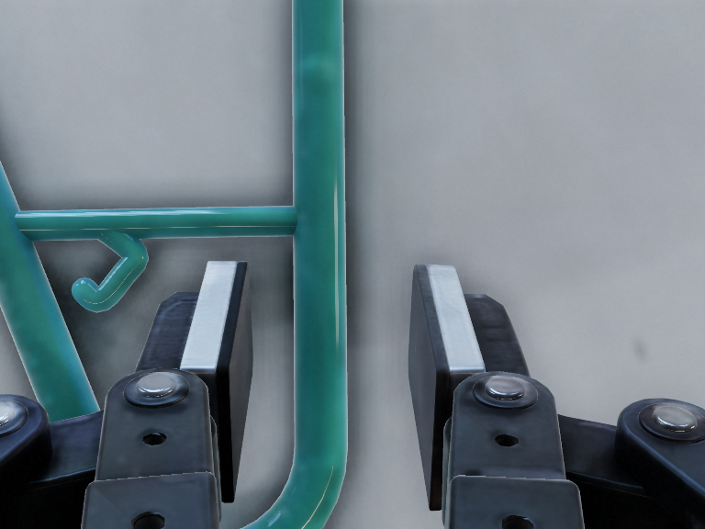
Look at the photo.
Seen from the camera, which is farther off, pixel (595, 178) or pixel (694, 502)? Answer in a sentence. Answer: Pixel (595, 178) is deeper.
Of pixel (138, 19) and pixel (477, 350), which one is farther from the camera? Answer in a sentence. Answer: Pixel (138, 19), it's more distant.
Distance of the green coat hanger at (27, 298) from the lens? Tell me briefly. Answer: Looks like 163mm.
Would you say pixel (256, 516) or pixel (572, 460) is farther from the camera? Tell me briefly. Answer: Farther: pixel (256, 516)
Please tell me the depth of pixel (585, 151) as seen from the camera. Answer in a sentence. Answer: It's roughly 178mm from the lens.
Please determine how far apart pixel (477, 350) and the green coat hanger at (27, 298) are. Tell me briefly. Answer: Roughly 79mm in a straight line.
